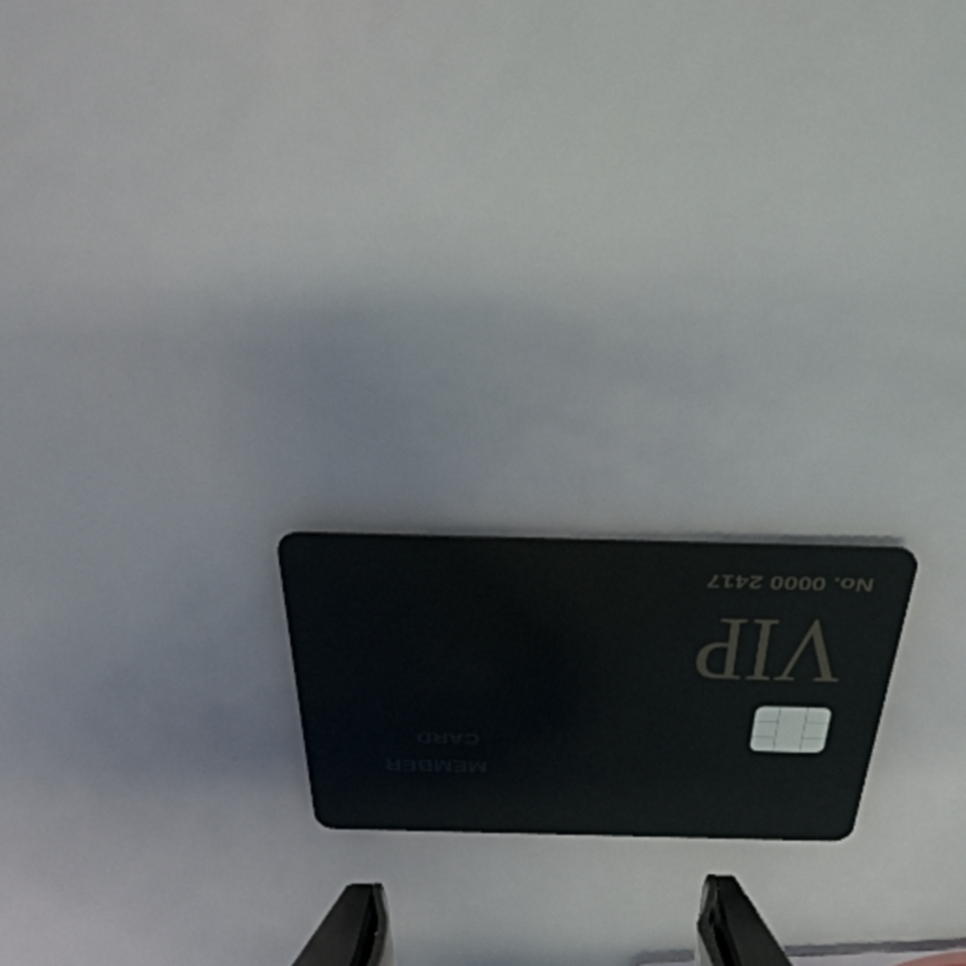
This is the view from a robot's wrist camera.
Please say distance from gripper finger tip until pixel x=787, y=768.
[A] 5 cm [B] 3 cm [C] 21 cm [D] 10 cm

A

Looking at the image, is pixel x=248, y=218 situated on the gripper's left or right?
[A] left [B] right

A

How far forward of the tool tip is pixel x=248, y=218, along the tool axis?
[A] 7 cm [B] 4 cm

B

